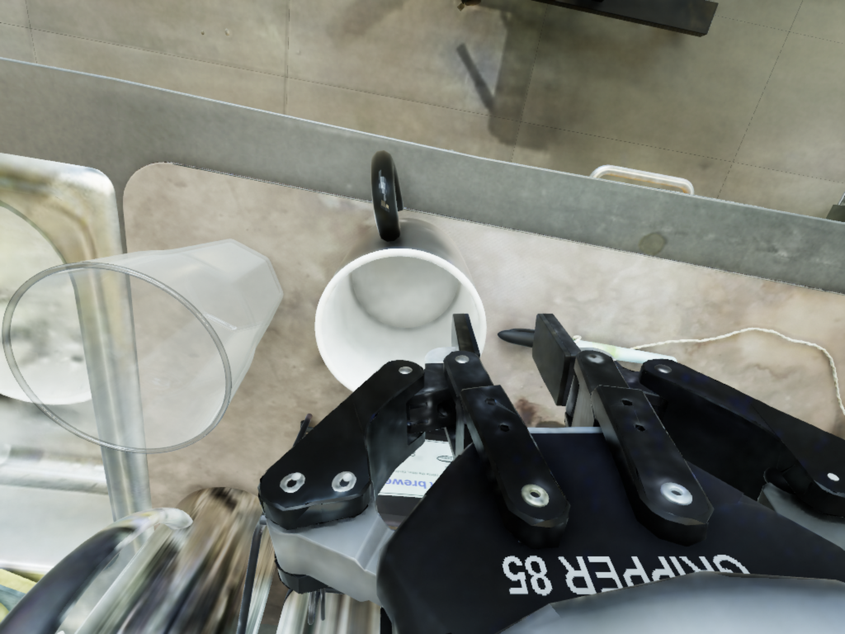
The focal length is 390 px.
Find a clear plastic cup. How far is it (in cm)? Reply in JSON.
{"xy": [126, 386], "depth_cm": 20.9}
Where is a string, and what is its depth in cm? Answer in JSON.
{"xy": [840, 403], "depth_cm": 32.1}
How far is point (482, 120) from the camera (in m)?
1.011
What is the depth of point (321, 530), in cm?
7.6
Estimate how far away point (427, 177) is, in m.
0.254
